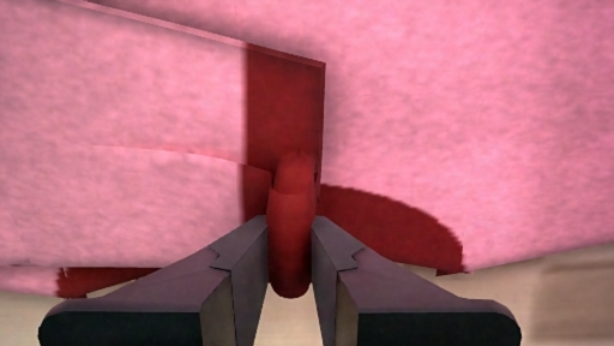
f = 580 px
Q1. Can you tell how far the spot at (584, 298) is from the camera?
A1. 22.6 cm

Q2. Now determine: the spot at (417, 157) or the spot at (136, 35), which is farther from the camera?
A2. the spot at (417, 157)

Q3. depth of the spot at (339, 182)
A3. 19.3 cm

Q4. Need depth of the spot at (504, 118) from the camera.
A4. 18.4 cm

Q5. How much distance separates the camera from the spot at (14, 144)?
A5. 17.6 cm

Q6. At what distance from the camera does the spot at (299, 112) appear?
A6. 16.4 cm

